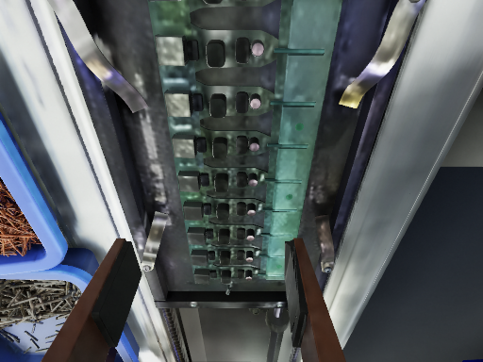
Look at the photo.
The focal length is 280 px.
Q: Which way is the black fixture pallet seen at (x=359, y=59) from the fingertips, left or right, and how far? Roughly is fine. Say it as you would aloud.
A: Right: eight centimetres.
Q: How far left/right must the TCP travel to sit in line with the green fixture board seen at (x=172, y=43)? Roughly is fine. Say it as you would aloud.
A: Left: two centimetres.
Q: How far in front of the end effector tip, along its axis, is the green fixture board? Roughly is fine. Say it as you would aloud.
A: Six centimetres.
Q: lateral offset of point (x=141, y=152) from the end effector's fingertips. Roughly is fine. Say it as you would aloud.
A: Left: five centimetres.
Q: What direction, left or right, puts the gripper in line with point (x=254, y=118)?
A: Right.
